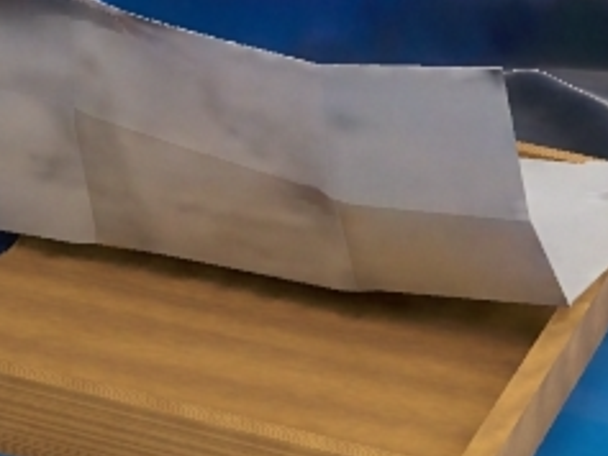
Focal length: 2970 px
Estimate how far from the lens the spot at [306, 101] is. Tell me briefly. Looks like 80.2 cm.
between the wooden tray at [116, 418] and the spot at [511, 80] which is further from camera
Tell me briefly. The farther one is the spot at [511, 80].
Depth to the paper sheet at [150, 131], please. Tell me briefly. Depth: 84.8 cm.
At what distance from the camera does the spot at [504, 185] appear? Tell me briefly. Somewhere near 81.0 cm.
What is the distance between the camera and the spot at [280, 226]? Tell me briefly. It's roughly 86.2 cm from the lens.
